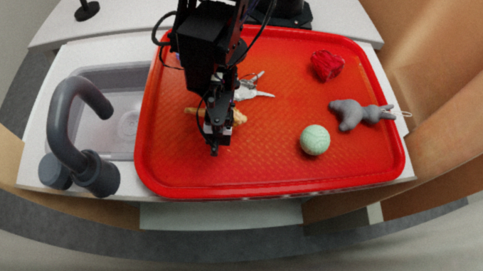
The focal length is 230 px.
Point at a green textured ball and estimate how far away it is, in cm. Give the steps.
Pixel: (314, 145)
Opposite edges: (315, 124), (315, 155)
Apparent span = 155 - 124 = 31 px
Actual span ≈ 4.0 cm
Depth = focal length · actual span / apparent span = 230 · 4.0 / 31 = 29.7 cm
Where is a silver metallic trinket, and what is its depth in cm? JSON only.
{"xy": [249, 86], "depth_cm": 35.6}
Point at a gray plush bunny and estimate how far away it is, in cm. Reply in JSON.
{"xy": [347, 108], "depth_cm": 34.1}
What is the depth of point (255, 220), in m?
0.895
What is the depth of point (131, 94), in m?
0.391
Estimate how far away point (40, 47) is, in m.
0.334
